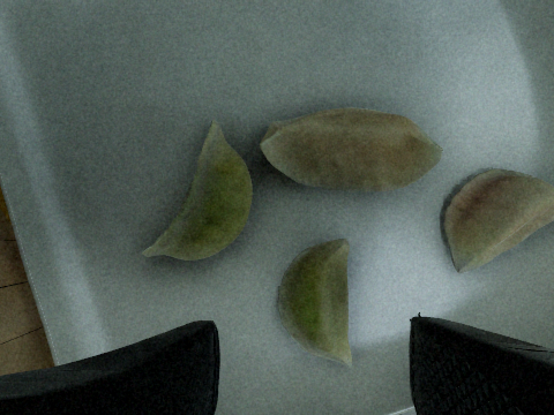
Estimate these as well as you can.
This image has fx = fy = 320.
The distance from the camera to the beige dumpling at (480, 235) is 11.4 cm.
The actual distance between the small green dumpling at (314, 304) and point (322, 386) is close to 3.9 cm.
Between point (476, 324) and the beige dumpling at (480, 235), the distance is 3.8 cm.
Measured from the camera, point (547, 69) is 12.6 cm away.
